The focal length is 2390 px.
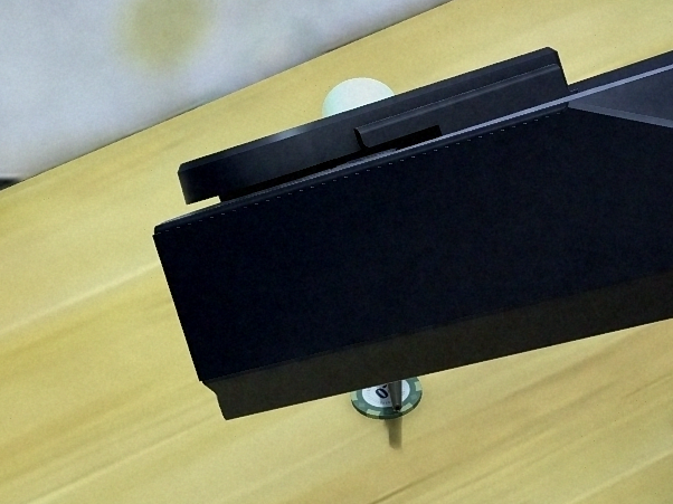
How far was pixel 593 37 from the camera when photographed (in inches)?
61.94

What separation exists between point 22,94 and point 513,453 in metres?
0.411

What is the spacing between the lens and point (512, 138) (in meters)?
0.841

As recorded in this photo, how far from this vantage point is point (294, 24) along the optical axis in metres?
1.569

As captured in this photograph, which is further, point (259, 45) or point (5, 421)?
point (259, 45)

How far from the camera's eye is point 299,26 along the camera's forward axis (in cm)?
157.1

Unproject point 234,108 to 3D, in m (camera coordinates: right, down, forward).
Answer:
(-0.066, -0.093, 1.555)

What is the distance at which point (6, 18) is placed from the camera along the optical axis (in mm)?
1448

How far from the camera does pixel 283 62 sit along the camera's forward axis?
1578 millimetres

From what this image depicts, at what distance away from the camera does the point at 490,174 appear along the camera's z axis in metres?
0.850

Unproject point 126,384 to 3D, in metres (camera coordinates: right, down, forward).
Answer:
(-0.119, 0.076, 1.356)

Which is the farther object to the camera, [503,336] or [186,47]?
[186,47]

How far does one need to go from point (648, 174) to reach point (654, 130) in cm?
1.6

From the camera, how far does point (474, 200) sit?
2.807ft

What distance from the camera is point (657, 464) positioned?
49.65 inches

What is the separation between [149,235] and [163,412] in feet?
0.535

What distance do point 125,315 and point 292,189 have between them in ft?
1.698

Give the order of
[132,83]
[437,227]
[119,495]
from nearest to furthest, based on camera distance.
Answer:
[437,227] → [119,495] → [132,83]

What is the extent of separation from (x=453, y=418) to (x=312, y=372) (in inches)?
15.42

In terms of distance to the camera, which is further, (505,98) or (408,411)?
(408,411)

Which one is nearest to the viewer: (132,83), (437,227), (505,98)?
(437,227)

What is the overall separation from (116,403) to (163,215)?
0.171 metres

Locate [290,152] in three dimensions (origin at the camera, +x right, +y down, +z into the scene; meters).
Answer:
(-0.018, -0.038, 0.919)
